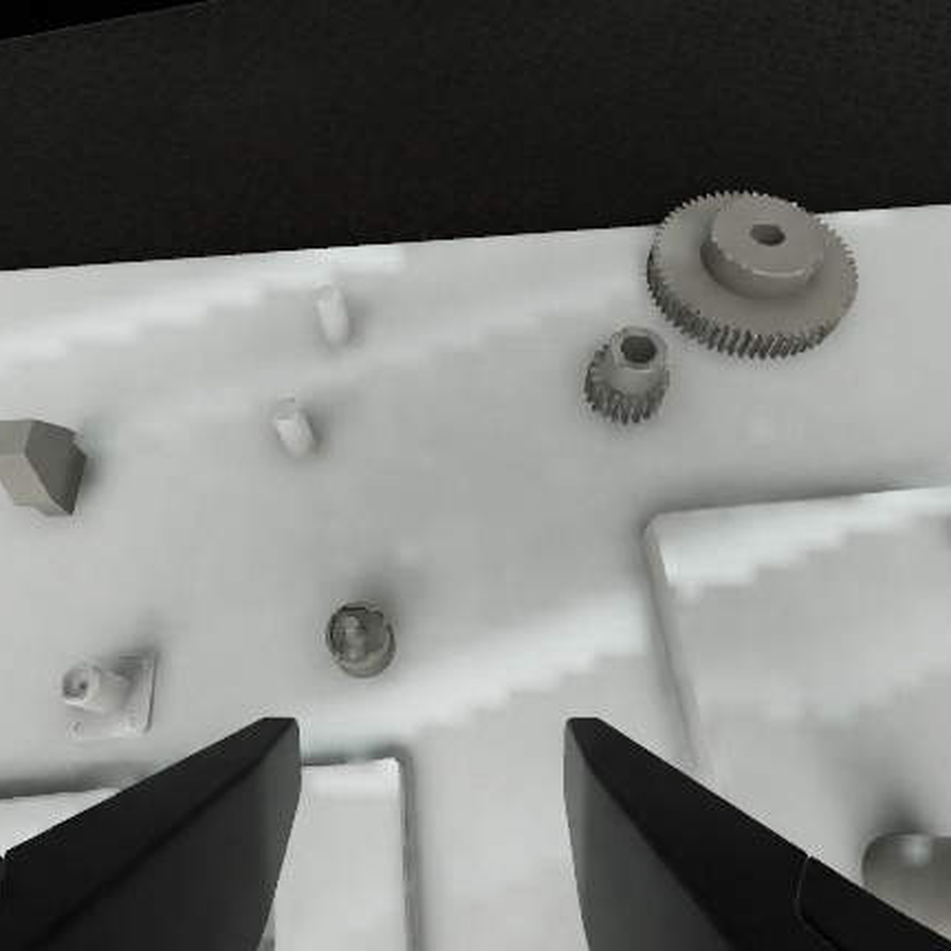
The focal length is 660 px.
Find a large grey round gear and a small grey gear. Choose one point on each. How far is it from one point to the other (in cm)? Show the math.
Large grey round gear: pixel (725, 263), depth: about 19.4 cm
Small grey gear: pixel (624, 395), depth: about 18.1 cm
Difference in the image plane: about 5.2 cm
Depth difference = 19.4 - 18.1 = 1.3 cm
Distance = sqrt(difference in the image plane^2 + depth difference^2) = sqrt(5.2^2 + 1.3^2) = 5.4 cm
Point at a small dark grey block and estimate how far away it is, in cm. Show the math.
Location: (45, 467)
Edges: (23, 506), (43, 422)
Apparent span = sqrt((43 - 23)^2 + (506 - 422)^2) = 86 px
Actual span: about 2.2 cm
Distance = focal length * actual span / apparent span = 660 * 2.2 / 86 = 16.9 cm
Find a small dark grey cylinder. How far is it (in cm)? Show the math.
Location: (368, 639)
Edges: (332, 654), (389, 626)
Apparent span = sqrt((389 - 332)^2 + (654 - 626)^2) = 64 px
Actual span: about 1.4 cm
Distance = focal length * actual span / apparent span = 660 * 1.4 / 64 = 14.4 cm
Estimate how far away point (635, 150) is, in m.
0.254
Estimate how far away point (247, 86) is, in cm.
27.2
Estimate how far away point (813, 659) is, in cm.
14.5
